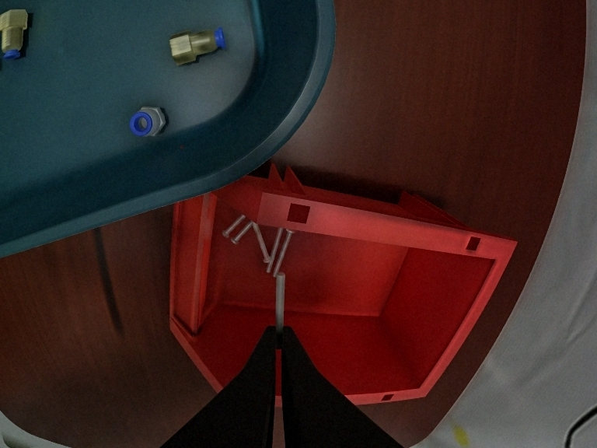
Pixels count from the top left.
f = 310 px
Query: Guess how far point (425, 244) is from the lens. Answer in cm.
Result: Roughly 11.0 centimetres.
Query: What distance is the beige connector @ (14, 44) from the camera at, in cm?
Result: That's 9.0 centimetres.
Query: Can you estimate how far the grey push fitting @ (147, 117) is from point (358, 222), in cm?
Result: They're about 9.6 centimetres apart.
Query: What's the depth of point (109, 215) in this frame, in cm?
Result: Close to 8.6 centimetres.
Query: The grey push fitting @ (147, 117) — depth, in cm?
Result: The camera is 11.3 centimetres from the grey push fitting @ (147, 117).
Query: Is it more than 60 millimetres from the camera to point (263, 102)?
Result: Yes
